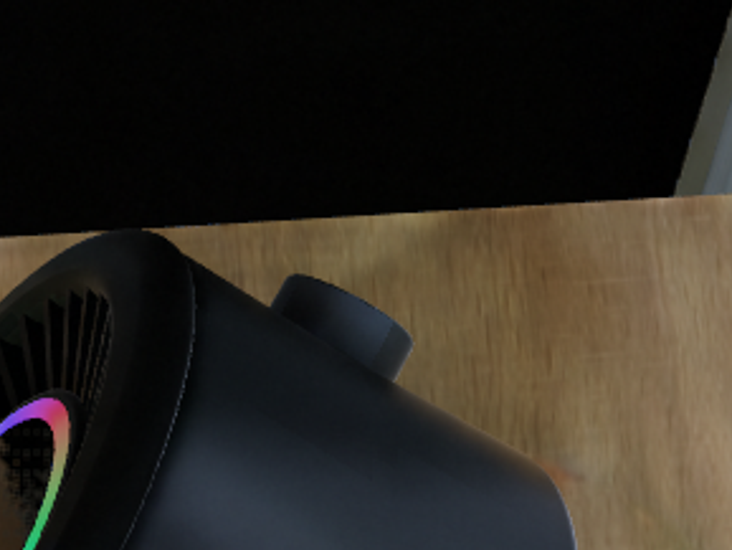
Which one is less deep in the scene, the spot at 578,434 or the spot at 409,39? The spot at 578,434, by the look of it.
In three-dimensional space, how far apart are the spot at 18,373 and the spot at 467,95? Somewhere around 0.92 metres.
What distance is the spot at 718,74 from the camera at? 1.37 metres, roughly.
Range to the spot at 272,422? Roughly 0.50 metres from the viewpoint.
Is the spot at 467,95 more remote from the camera than the spot at 18,373? Yes or no? yes
